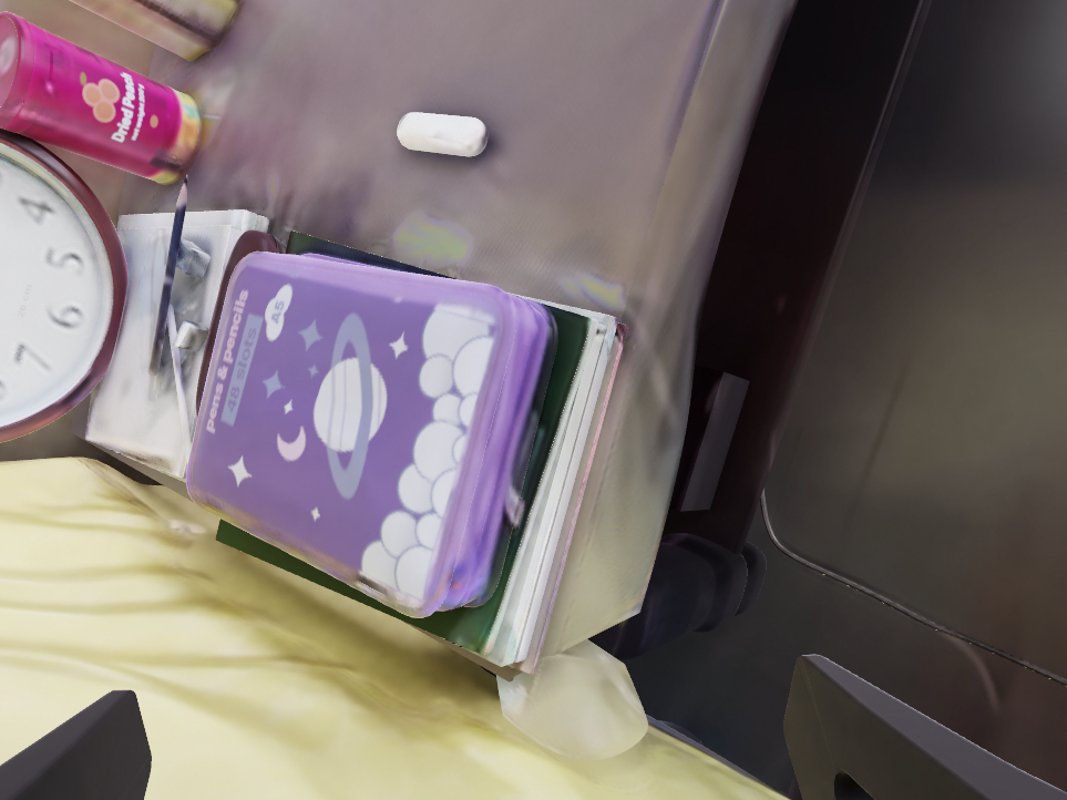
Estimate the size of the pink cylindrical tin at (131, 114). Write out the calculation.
Actual span ≈ 14.0 cm
Edges: (31, 80), (200, 139)
Span in pixels = sqrt((200 - 31)^2 + (139 - 80)^2) = 179 px
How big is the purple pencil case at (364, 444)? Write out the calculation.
Actual span ≈ 18.2 cm
Edges: (336, 578), (401, 271)
Span in pixels = sqrt((401 - 336)^2 + (578 - 271)^2) = 314 px
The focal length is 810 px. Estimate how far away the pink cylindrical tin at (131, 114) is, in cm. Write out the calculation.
Depth = focal length * actual span / span in pixels = 810 * 14.0 / 179 = 63.4 cm
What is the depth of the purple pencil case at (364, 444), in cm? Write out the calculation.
Depth = focal length * actual span / span in pixels = 810 * 18.2 / 314 = 46.9 cm
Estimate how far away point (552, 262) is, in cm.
49.3
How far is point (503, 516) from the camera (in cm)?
44.8
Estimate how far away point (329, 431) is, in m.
0.471
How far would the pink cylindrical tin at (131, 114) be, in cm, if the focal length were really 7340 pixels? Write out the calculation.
Depth = focal length * actual span / span in pixels = 7340 * 14.0 / 179 = 574.1 cm
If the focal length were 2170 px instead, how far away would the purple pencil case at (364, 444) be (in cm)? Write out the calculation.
Depth = focal length * actual span / span in pixels = 2170 * 18.2 / 314 = 125.8 cm
